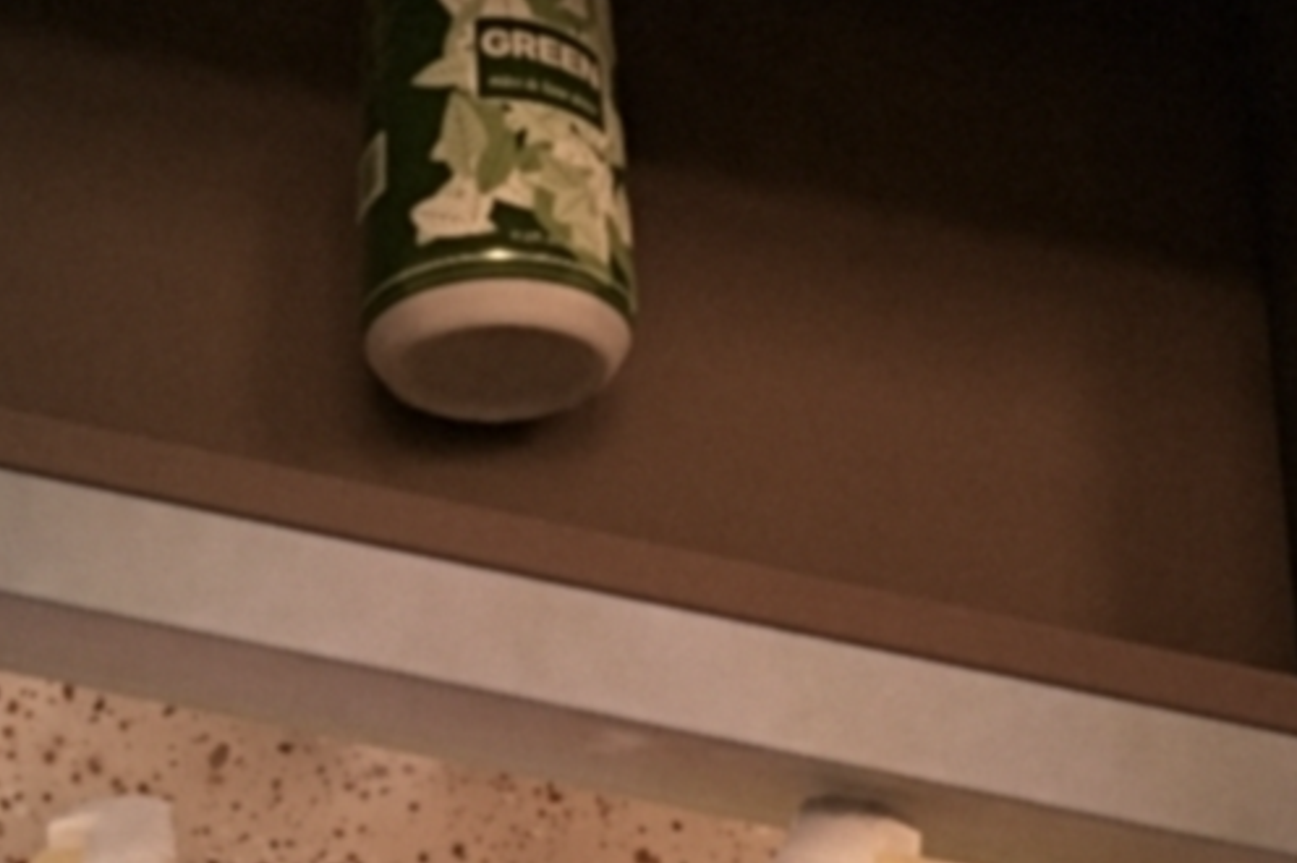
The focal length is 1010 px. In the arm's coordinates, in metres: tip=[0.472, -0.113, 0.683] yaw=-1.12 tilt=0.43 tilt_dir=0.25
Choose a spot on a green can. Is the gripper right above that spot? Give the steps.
Green can: at (451, 278)
Going straight down, the gripper lands at: (437, 848)
Offset right in the image ≈ -0.011 m
Offset up in the image ≈ 0.106 m
Image right, in the arm's axes = (cos(yaw), sin(yaw)) = (cos(-1.12), sin(-1.12)) = (0.436, -0.900)
Image up, in the arm's axes = (-sin(yaw), cos(yaw)) = (0.900, 0.436)
Move = offset right × image right + offset up × image up = -0.011 × (0.436, -0.900) + 0.106 × (0.900, 0.436) = (0.091, 0.056) m
Target = tip + move = (0.472, -0.113) + (0.091, 0.056) = (0.563, -0.057) m
Length of the move = √(0.091² + 0.056²) = 0.107 m
Lined up (within 0.02 m)? 0.107 ≥ 0.02, so no
